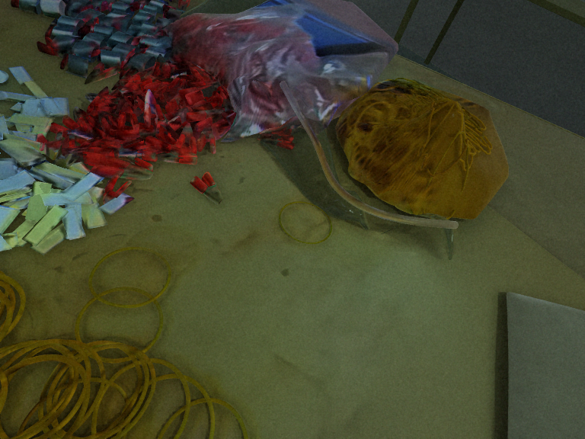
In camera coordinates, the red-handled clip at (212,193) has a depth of 267 mm.
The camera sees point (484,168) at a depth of 328 mm.
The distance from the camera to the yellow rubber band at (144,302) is 198 mm.
